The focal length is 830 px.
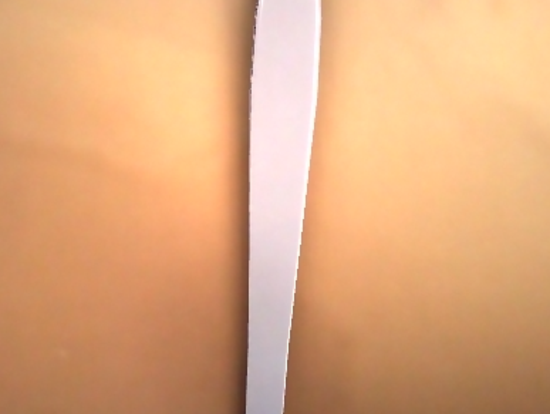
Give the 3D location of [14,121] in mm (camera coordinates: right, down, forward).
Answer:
(-42, -14, 133)

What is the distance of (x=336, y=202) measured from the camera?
0.137m

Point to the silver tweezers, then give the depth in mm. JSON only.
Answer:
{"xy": [286, 148], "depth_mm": 129}

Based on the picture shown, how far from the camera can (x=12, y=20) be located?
13.1cm

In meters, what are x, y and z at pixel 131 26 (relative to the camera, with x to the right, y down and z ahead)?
(-0.023, -0.029, 0.132)

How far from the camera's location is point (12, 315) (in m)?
0.136

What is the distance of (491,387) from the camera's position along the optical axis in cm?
14.2

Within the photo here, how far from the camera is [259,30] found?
0.126 m

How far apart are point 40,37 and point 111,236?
0.112ft

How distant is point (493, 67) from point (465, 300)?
0.126ft

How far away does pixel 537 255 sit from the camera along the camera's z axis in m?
0.140

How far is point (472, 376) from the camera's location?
0.466 feet

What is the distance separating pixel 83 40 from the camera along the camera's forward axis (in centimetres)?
13.2

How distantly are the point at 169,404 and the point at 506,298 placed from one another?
0.192 ft

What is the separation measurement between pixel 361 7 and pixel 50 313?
0.233ft
